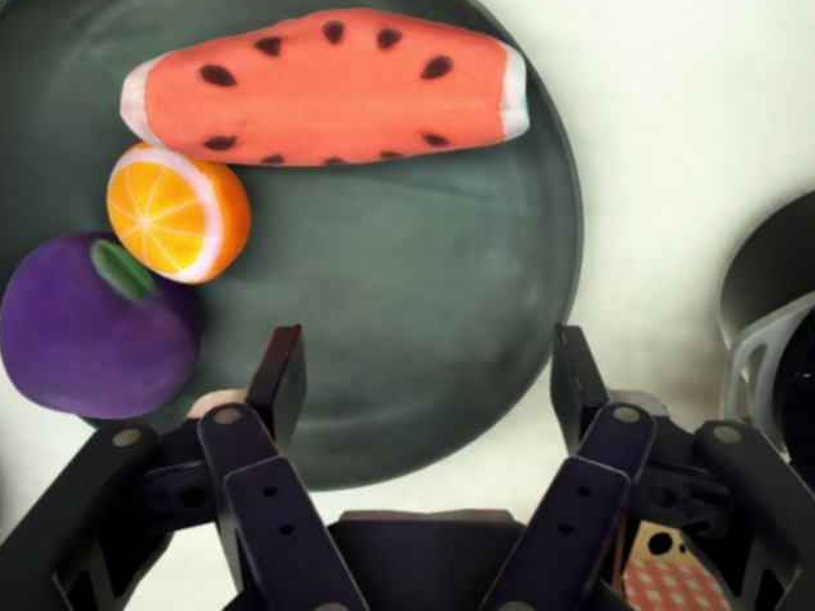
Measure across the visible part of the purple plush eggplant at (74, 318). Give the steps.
Actual span ≈ 7.7 cm
Opposite edges: (13, 274), (177, 391)
Span in the image = √((177 − 13)² + (391 − 274)²) = 201 px
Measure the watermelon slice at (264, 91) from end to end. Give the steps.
Actual span ≈ 13.0 cm
Opposite edges: (121, 101), (525, 74)
Span in the image = √((525 − 121)² + (101 − 74)²) = 405 px
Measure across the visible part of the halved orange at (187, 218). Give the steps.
Actual span ≈ 5.3 cm
Opposite edges: (107, 197), (247, 234)
Span in the image = √((247 − 107)² + (234 − 197)²) = 145 px
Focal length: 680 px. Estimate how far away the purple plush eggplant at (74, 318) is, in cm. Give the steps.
Depth = focal length × actual span / span in the image = 680 × 7.7 / 201 = 26.0 cm
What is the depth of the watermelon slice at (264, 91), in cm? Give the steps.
Depth = focal length × actual span / span in the image = 680 × 13.0 / 405 = 21.8 cm
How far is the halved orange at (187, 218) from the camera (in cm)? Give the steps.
Depth = focal length × actual span / span in the image = 680 × 5.3 / 145 = 24.9 cm
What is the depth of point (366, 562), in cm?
10.9
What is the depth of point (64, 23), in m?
0.256
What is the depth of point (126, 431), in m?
0.134
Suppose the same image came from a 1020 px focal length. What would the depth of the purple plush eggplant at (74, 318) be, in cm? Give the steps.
Depth = focal length × actual span / span in the image = 1020 × 7.7 / 201 = 39.1 cm
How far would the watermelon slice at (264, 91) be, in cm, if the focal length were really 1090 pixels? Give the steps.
Depth = focal length × actual span / span in the image = 1090 × 13.0 / 405 = 35.0 cm
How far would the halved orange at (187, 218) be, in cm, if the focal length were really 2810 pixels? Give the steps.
Depth = focal length × actual span / span in the image = 2810 × 5.3 / 145 = 102.7 cm
